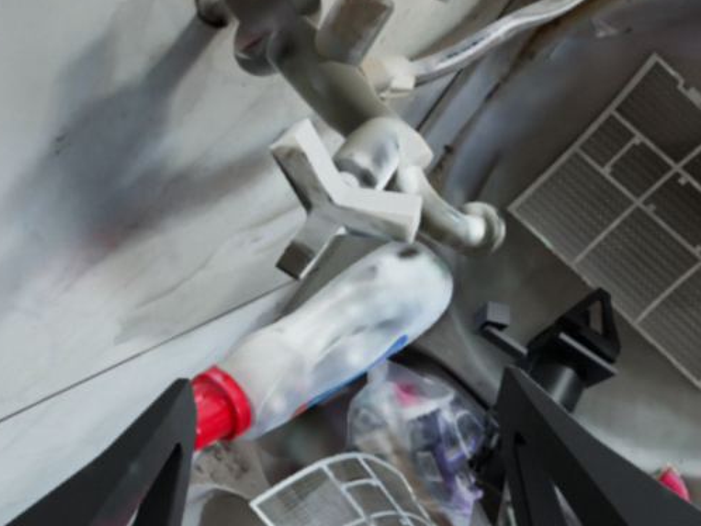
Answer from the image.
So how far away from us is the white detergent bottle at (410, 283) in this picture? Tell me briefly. 60.1 cm.
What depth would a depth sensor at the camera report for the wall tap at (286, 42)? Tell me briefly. Estimated at 26.1 cm.
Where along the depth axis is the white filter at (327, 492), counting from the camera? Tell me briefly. Estimated at 73.5 cm.
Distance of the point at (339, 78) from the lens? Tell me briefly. Around 25.4 cm.
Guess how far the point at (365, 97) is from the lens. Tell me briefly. Somewhere near 25.3 cm.
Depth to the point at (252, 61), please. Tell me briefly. The point at (252, 61) sits about 27.3 cm away.
